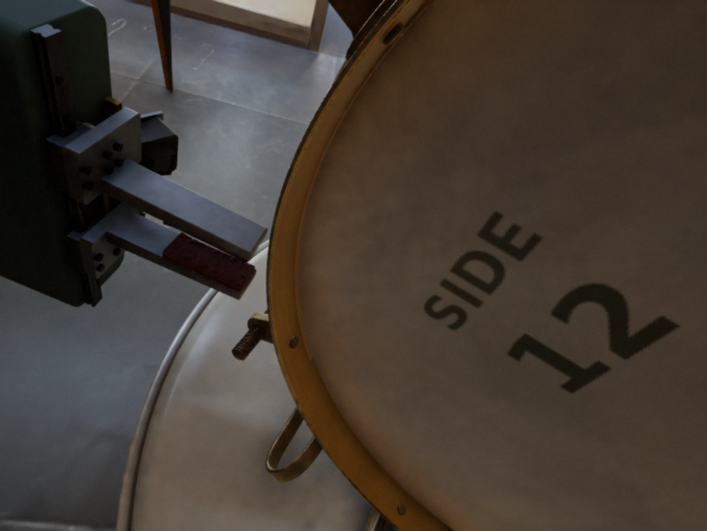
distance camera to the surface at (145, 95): 126.4cm.
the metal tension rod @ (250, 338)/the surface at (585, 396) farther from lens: The metal tension rod @ (250, 338).
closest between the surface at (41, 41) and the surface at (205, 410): The surface at (41, 41).
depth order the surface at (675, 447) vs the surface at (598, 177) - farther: The surface at (675, 447).
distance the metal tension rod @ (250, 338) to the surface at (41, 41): 12.0cm.
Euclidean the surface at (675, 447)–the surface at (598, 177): 9.3cm.
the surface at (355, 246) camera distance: 14.1cm.
